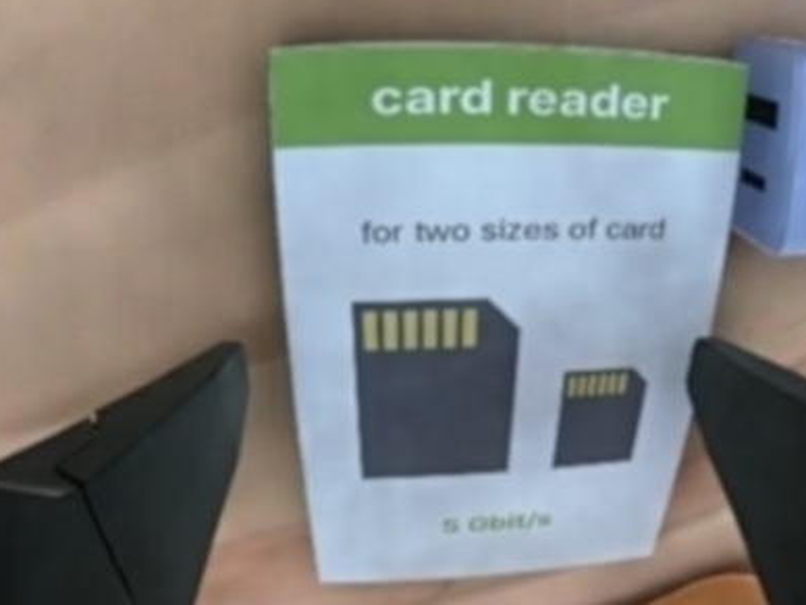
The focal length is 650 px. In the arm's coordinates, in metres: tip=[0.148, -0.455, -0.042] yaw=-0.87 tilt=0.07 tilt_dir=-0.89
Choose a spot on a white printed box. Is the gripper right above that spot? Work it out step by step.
White printed box: at (522, 421)
Spot straight below the gripper: (465, 363)
Offset right in the image ≈ 0.012 m
Offset up in the image ≈ -0.014 m
Image right, in the arm's axes = (cos(yaw), sin(yaw)) = (cos(-0.87), sin(-0.87)) = (0.645, -0.764)
Image up, in the arm's axes = (-sin(yaw), cos(yaw)) = (0.764, 0.645)
Move = offset right × image right + offset up × image up = 0.012 × (0.645, -0.764) + (-0.014) × (0.764, 0.645) = (-0.003, -0.018) m
Goal = tip + move = (0.148, -0.455) + (-0.003, -0.018) = (0.145, -0.473) m
Distance to move = √((-0.003)² + (-0.018)²) = 0.018 m
Lined up (within 0.02 m)? 0.018 < 0.02, so yes
